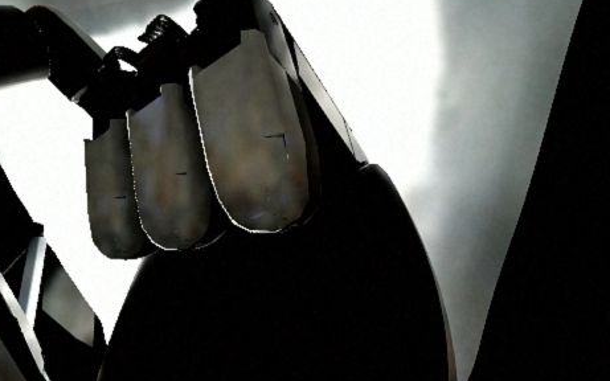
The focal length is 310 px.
Prompt: What's the camera depth reading for the point at (277,31)? Tell me briefly.
Response: The camera is 2.4in from the point at (277,31).

Prompt: Find the distance between the point at (220,365) and the point at (274,322). Tell me briefly.
Response: I'd say 0.6in.

Prompt: How distant is the point at (256,273) from the point at (188,353)? Tell me briefly.
Response: Around 0.9in, point to point.

Prompt: I need to know if the point at (256,273) is closer than 1in to the camera.
Response: no

Prompt: please estimate depth for the point at (220,365)
Tell me briefly.
Response: It's roughly 2.5in from the lens.

